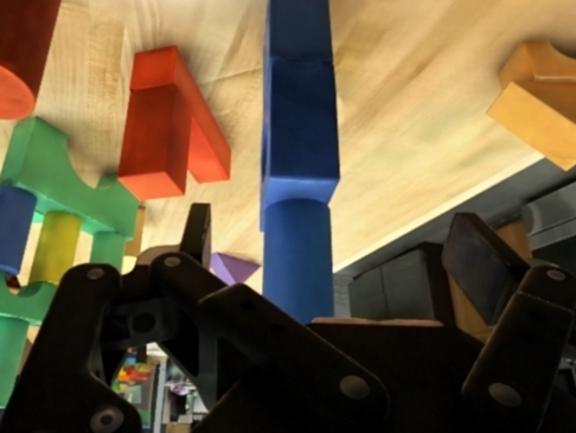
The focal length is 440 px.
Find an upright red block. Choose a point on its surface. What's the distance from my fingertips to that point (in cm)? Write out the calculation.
Where the fingertips would meet: at (323, 212), depth ~ 17.1 cm
Upright red block: at (164, 108), depth ~ 32.1 cm
Forward = object depth - fingertip depth = 32.1 - 17.1 = 15.0 cm
Right of the fingertips ~ -8.8 cm
Down from the fingertips ~ -8.0 cm
Distance = sqrt(forward**2 + right**2 + down**2) = sqrt(15.0**2 + (-8.8)**2 + (-8.0)**2) = 19.1 cm
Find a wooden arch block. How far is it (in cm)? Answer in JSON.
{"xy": [530, 62], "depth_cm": 31.8}
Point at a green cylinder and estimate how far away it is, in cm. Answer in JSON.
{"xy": [4, 363], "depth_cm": 37.6}
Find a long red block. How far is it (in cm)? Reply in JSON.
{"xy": [202, 166], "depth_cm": 43.4}
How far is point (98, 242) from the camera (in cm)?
48.8
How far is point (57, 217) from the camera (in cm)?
44.5
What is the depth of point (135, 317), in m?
0.11
